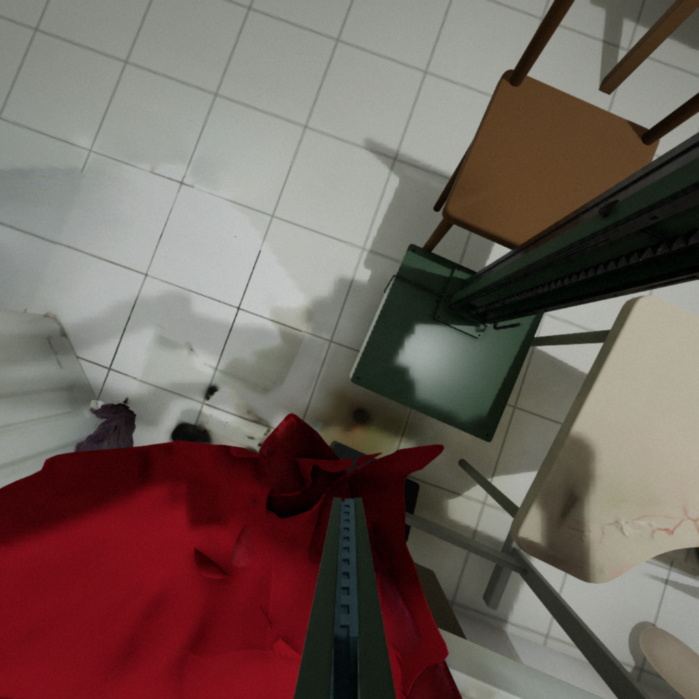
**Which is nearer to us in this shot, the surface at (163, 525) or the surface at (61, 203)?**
the surface at (163, 525)

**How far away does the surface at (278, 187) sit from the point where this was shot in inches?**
38.5 inches

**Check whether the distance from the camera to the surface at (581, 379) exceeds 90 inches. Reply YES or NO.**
NO

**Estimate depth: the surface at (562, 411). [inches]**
38.0 inches

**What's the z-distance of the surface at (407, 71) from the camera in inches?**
39.6 inches

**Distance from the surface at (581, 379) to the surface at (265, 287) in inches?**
59.3 inches

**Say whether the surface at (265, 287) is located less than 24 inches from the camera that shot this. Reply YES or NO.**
NO

